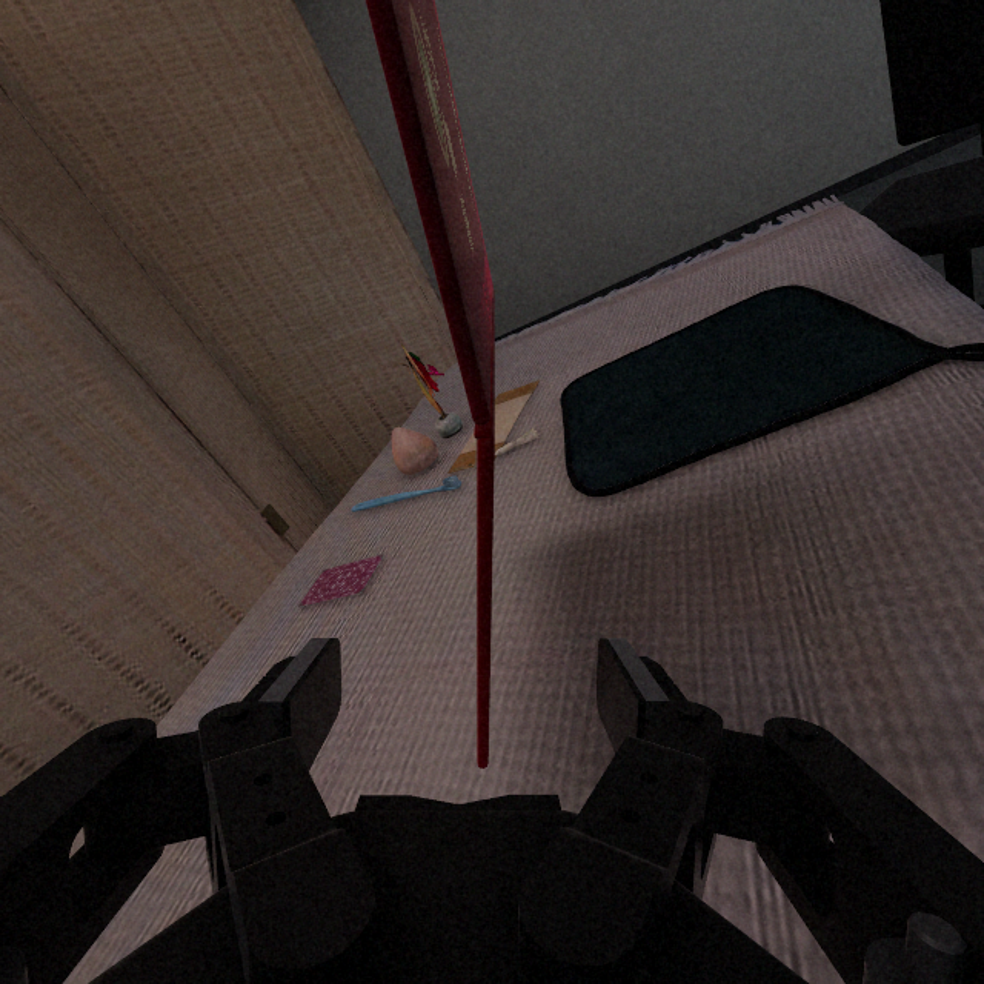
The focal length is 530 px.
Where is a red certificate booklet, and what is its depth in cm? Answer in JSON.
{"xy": [443, 242], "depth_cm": 12.1}
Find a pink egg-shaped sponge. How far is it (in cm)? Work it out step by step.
Pixel: (409, 455)
Endpoints: (392, 451), (438, 451)
Size in the image = 438 − 392 = 46 px
Actual size ≈ 6.2 cm
Depth = focal length × actual size / size in the image = 530 × 6.2 / 46 = 71.4 cm
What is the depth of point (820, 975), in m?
0.17
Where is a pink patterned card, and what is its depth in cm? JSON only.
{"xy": [345, 575], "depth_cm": 57.7}
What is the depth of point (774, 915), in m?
0.19
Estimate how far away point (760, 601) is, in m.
0.30
